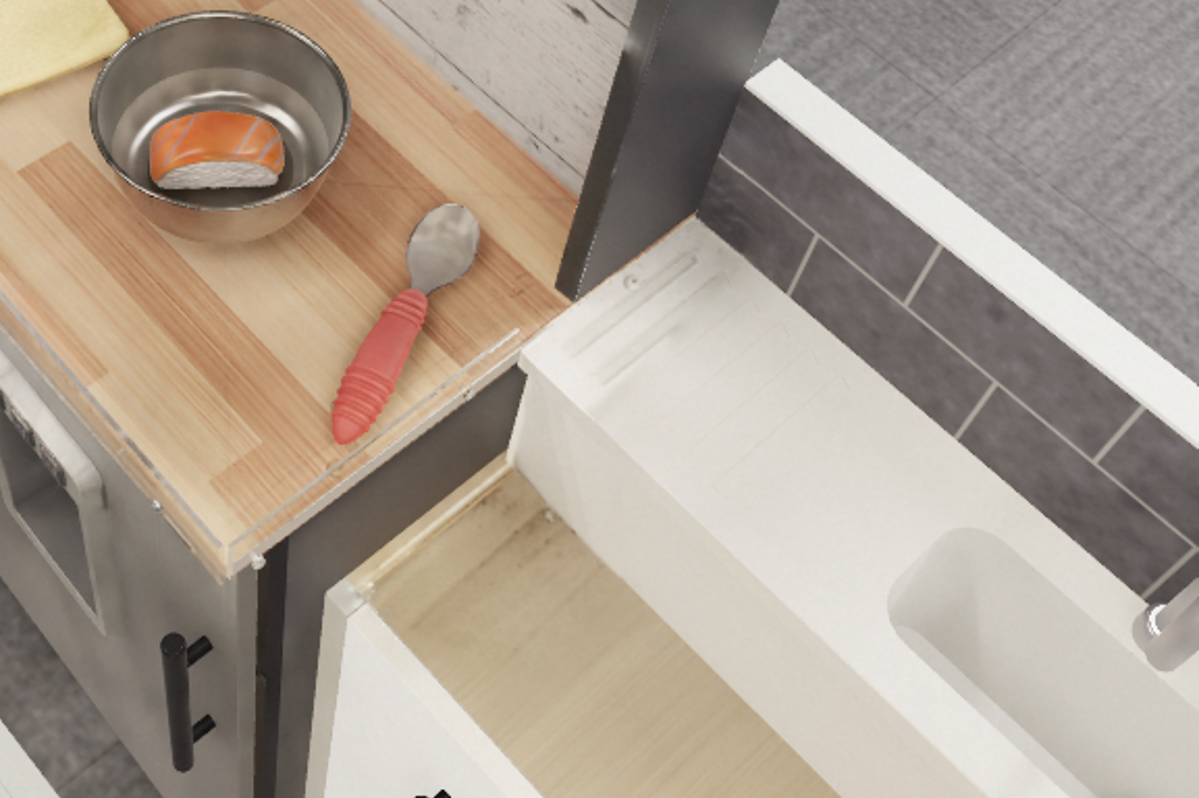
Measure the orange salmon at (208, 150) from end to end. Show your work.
True span ≈ 6.1 cm
Opposite edges: (150, 150), (282, 150)
Span in the image = 282 − 150 = 132 px
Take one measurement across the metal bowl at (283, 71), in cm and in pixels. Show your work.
True span ≈ 11.5 cm
Opposite edges: (106, 60), (323, 182)
Span in the image = √((323 − 106)² + (182 − 60)²) = 249 px
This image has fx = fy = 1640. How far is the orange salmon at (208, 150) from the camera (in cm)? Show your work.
Distance = focal length × true span / span in the image = 1640 × 6.1 / 132 = 75.8 cm
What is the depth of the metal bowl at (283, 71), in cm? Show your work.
Distance = focal length × true span / span in the image = 1640 × 11.5 / 249 = 75.7 cm
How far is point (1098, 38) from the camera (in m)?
1.717
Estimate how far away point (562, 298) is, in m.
0.740
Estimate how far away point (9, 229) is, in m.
0.739
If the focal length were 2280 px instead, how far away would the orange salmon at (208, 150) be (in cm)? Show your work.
Distance = focal length × true span / span in the image = 2280 × 6.1 / 132 = 105.4 cm
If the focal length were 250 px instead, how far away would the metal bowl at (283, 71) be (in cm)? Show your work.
Distance = focal length × true span / span in the image = 250 × 11.5 / 249 = 11.5 cm
